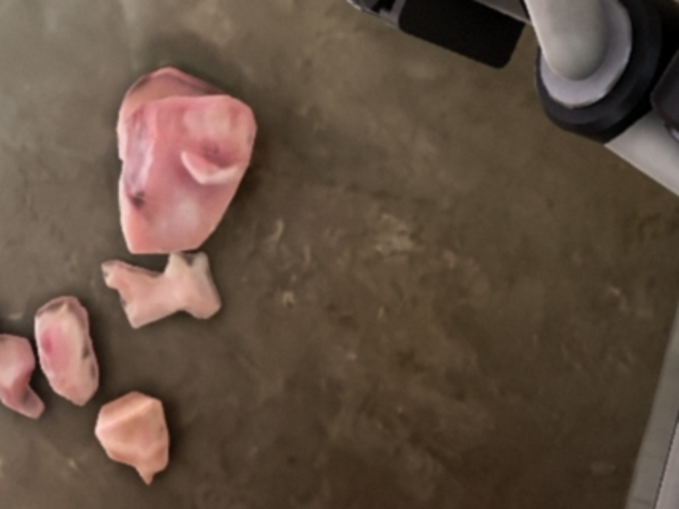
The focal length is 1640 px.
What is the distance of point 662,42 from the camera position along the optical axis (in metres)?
0.558

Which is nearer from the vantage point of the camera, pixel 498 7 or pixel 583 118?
pixel 583 118

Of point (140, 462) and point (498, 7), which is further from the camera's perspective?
point (140, 462)

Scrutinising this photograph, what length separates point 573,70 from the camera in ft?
1.856

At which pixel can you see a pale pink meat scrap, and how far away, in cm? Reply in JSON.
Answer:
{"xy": [195, 292], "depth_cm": 89.2}

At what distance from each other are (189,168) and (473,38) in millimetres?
215

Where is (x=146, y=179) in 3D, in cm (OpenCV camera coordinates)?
(-10.0, -3.9, 85.2)

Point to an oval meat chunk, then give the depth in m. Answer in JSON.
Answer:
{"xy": [57, 336], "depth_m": 0.900}

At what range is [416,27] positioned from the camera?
0.655 metres

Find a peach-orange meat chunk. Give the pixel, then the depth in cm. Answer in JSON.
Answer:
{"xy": [138, 444], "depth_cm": 89.5}

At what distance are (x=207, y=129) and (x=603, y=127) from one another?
31.4 centimetres

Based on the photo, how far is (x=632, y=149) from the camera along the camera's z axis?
0.571 meters

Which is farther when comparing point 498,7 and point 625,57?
point 498,7

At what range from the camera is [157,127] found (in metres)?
0.850

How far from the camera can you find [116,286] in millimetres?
905

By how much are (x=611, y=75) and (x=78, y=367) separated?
16.94 inches

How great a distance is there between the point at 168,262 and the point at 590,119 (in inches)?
14.90

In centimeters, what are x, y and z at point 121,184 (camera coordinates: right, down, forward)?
(-11.5, -3.7, 87.0)

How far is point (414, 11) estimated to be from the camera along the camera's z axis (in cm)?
65.2

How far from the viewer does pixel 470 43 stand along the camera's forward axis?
26.54 inches
